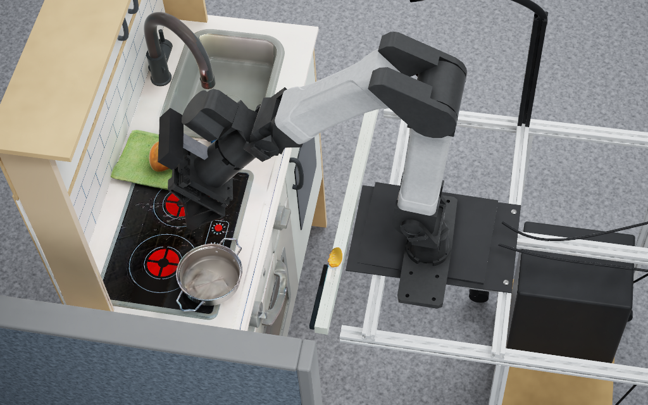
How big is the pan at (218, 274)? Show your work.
Actual size ≈ 10.1 cm
Edge pixels: (175, 275), (242, 273)
Size in the image = sqrt((242 - 175)^2 + (275 - 273)^2) = 67 px
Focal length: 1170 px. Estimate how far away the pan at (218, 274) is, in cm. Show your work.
Depth = focal length * actual size / size in the image = 1170 * 10.1 / 67 = 176.4 cm
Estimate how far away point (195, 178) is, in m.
1.70
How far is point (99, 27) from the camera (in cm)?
153.7
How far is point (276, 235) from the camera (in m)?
2.00
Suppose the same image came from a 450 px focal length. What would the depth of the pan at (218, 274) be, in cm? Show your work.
Depth = focal length * actual size / size in the image = 450 * 10.1 / 67 = 67.8 cm
